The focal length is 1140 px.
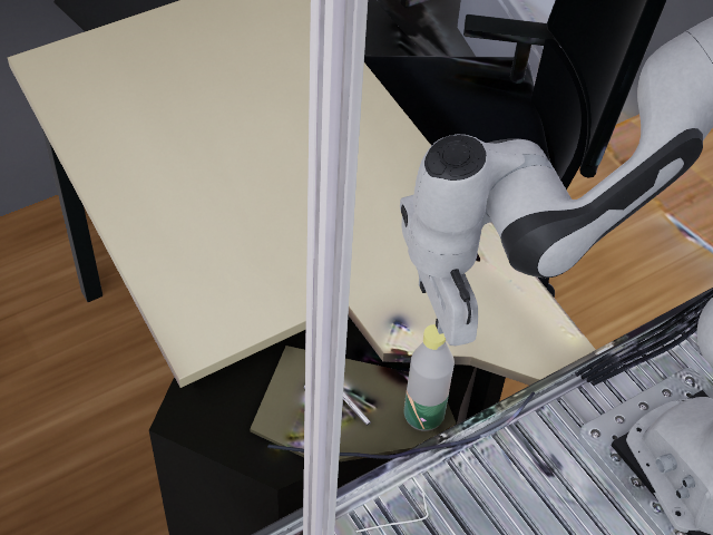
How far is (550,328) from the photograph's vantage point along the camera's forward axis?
1.796 meters

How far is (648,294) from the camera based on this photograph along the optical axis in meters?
2.760

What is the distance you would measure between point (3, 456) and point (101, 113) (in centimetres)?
81.9

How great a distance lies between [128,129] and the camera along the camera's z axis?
6.672 feet

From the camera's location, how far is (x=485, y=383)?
6.164 ft

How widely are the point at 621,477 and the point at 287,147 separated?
83.2 cm

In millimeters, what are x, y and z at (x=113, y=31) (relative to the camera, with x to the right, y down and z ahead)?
(-471, -456, 2201)

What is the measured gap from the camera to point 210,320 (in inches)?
69.89

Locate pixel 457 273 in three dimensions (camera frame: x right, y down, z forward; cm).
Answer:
(12.4, 0.8, 140.4)

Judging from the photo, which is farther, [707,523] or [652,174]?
[707,523]

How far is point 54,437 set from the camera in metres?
2.446

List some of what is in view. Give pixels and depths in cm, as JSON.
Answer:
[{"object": "water bottle", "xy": [427, 416], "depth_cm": 168.8}]

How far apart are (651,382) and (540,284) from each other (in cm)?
25.3

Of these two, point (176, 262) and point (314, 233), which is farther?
point (176, 262)

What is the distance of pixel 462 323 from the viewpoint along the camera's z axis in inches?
55.49

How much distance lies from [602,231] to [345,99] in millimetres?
591

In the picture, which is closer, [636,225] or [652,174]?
[652,174]

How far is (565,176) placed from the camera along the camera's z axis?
223.4 centimetres
